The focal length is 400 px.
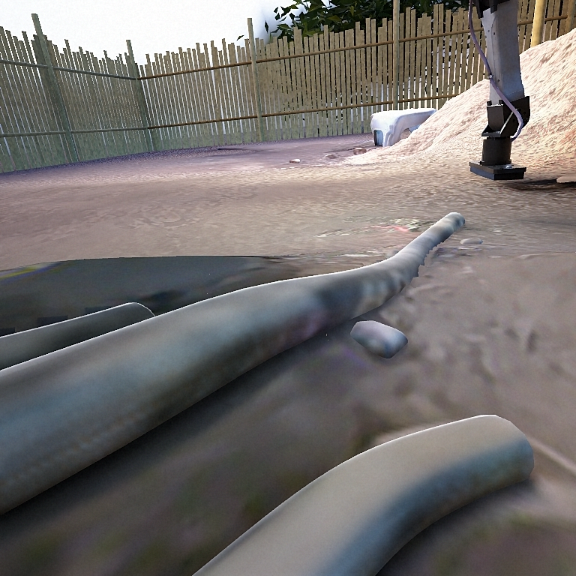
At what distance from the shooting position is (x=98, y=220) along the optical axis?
86.8 cm

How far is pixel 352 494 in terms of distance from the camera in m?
0.082

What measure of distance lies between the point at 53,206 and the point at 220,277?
1.136 meters

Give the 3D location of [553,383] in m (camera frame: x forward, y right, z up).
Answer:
(0.167, 0.111, -0.040)

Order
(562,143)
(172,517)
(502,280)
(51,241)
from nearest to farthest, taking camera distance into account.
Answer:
(172,517) → (502,280) → (51,241) → (562,143)

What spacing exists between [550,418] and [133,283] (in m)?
0.188

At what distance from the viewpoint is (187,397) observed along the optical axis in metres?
0.113

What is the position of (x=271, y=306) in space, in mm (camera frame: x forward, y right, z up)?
(149, -6, -7)

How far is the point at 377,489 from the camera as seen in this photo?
8.4 cm

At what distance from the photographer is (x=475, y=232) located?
48.5cm

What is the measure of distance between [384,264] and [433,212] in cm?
41.5

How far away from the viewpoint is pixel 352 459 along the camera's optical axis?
0.320ft

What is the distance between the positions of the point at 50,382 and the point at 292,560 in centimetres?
6.3

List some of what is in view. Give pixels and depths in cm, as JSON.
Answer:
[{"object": "long stick", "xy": [98, 411], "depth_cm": 9.2}, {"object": "grey pebble", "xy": [374, 338], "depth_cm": 17.8}]

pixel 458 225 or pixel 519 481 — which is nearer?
pixel 519 481

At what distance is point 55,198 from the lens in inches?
52.11

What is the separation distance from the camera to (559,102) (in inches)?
44.65

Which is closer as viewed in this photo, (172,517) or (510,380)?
(172,517)
